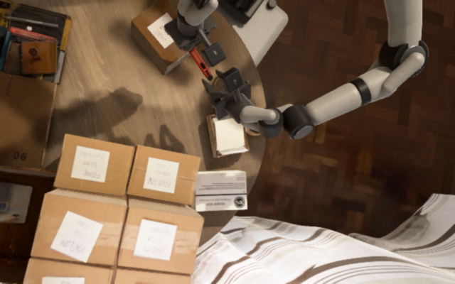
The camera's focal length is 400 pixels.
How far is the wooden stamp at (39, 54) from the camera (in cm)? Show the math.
Physical size: about 8.6 cm
Edge pixels: (39, 41), (39, 73)
Size in the image = 73 - 41 = 32 px
Depth = focal length * physical size / size in the image = 400 * 8.6 / 32 = 107.5 cm
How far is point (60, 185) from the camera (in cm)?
84.5
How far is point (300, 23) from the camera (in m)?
2.119
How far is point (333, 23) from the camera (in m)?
2.169
